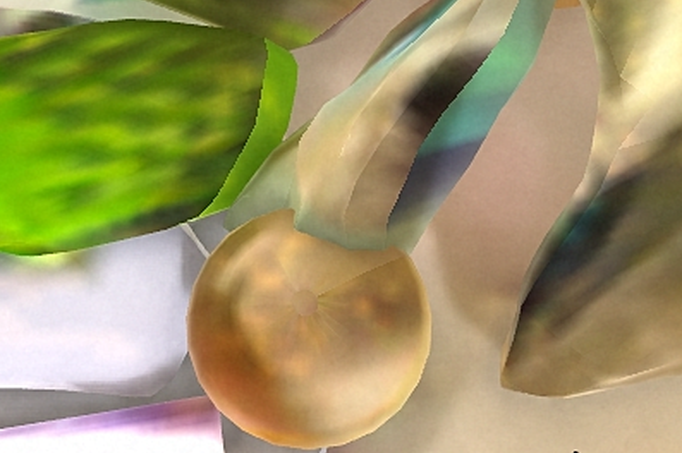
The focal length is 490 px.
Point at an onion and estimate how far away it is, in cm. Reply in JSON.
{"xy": [265, 302], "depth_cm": 10.7}
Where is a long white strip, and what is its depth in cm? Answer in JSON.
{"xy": [74, 446], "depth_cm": 12.9}
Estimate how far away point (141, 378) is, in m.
0.14
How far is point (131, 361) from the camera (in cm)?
14.2
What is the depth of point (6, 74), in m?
0.13
